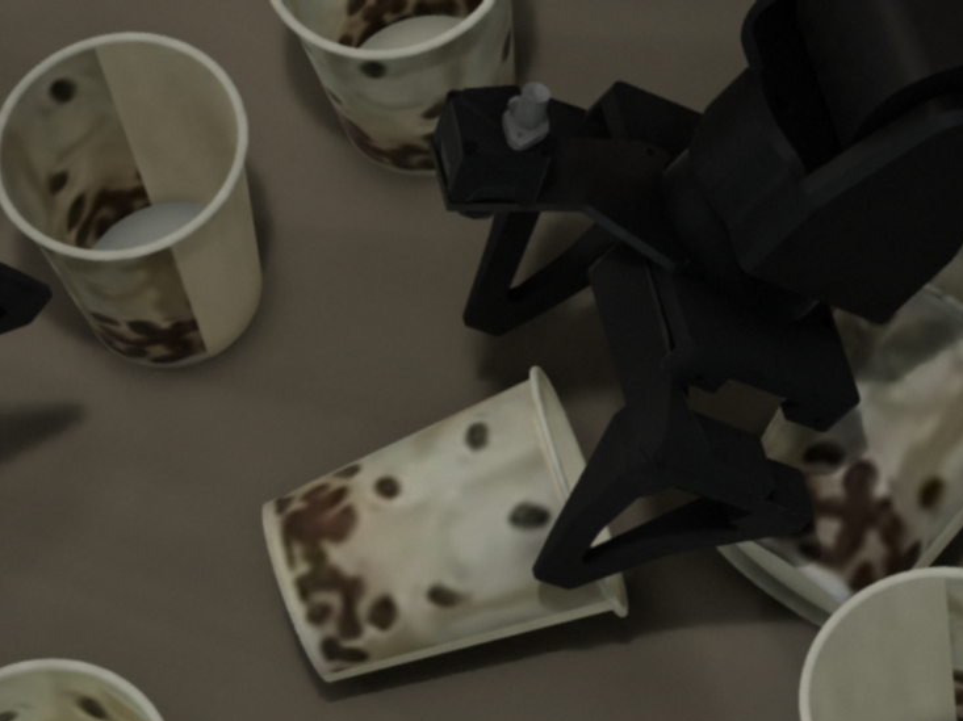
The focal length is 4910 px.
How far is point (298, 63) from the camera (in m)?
1.574
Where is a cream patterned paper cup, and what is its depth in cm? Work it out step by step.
Location: (418, 519)
Edges: (404, 438), (472, 645)
Size in pixels = √((472 − 404)² + (645 − 438)²) = 218 px
Actual size ≈ 6.4 cm
Depth = focal length × actual size ÷ size in pixels = 4910 × 6.4 ÷ 218 = 144.1 cm
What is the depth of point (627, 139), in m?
1.379
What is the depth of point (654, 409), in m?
1.340
